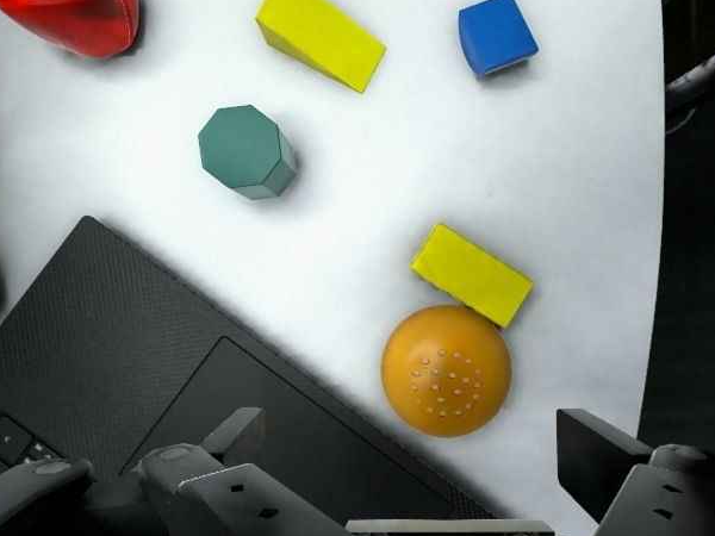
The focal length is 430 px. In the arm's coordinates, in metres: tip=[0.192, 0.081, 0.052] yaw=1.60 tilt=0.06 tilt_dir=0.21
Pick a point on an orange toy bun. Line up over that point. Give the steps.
Orange toy bun: pixel (455, 355)
Going straight down, the gripper lands at: (390, 364)
Gap right in the image ≈ 0.032 m
Gap up in the image ≈ 0.006 m
Image right, in the arm's axes = (cos(yaw), sin(yaw)) = (cos(1.60), sin(1.60)) = (-0.029, 1.000)
Image up, in the arm's axes = (-sin(yaw), cos(yaw)) = (-1.000, -0.029)
Move = gap right × image right + gap up × image up = 0.032 × (-0.029, 1.000) + 0.006 × (-1.000, -0.029) = (-0.007, 0.032) m
New position = tip + move = (0.192, 0.081) + (-0.007, 0.032) = (0.185, 0.113) m
Length of the move = √((-0.007)² + 0.032²) = 0.033 m
Lined up already (within 0.02 m)? 0.033 ≥ 0.02, so no
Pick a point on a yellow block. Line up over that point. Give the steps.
Yellow block: pixel (468, 279)
Going straight down, the gripper lands at: (390, 364)
Gap right in the image ≈ 0.040 m
Gap up in the image ≈ 0.045 m
Image right, in the arm's axes = (cos(yaw), sin(yaw)) = (cos(1.60), sin(1.60)) = (-0.029, 1.000)
Image up, in the arm's axes = (-sin(yaw), cos(yaw)) = (-1.000, -0.029)
Move = gap right × image right + gap up × image up = 0.040 × (-0.029, 1.000) + 0.045 × (-1.000, -0.029) = (-0.046, 0.039) m
New position = tip + move = (0.192, 0.081) + (-0.046, 0.039) = (0.146, 0.120) m
Length of the move = √((-0.046)² + 0.039²) = 0.060 m
Lined up already (within 0.02 m)? 0.060 ≥ 0.02, so no
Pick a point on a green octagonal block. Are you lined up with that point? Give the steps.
Green octagonal block: pixel (254, 172)
Going straight down, the gripper lands at: (390, 364)
Gap right in the image ≈ -0.065 m
Gap up in the image ≈ 0.096 m
Image right, in the arm's axes = (cos(yaw), sin(yaw)) = (cos(1.60), sin(1.60)) = (-0.029, 1.000)
Image up, in the arm's axes = (-sin(yaw), cos(yaw)) = (-1.000, -0.029)
Move = gap right × image right + gap up × image up = -0.065 × (-0.029, 1.000) + 0.096 × (-1.000, -0.029) = (-0.094, -0.068) m
New position = tip + move = (0.192, 0.081) + (-0.094, -0.068) = (0.098, 0.013) m
Length of the move = √((-0.094)² + (-0.068)²) = 0.116 m
Lined up (within 0.02 m)? 0.116 ≥ 0.02, so no
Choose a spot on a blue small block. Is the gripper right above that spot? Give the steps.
Blue small block: pixel (486, 48)
Going straight down, the gripper lands at: (390, 364)
Gap right in the image ≈ 0.049 m
Gap up in the image ≈ 0.164 m
Image right, in the arm's axes = (cos(yaw), sin(yaw)) = (cos(1.60), sin(1.60)) = (-0.029, 1.000)
Image up, in the arm's axes = (-sin(yaw), cos(yaw)) = (-1.000, -0.029)
Move = gap right × image right + gap up × image up = 0.049 × (-0.029, 1.000) + 0.164 × (-1.000, -0.029) = (-0.165, 0.044) m
New position = tip + move = (0.192, 0.081) + (-0.165, 0.044) = (0.027, 0.125) m
Length of the move = √((-0.165)² + 0.044²) = 0.171 m
Lined up (within 0.02 m)? 0.171 ≥ 0.02, so no
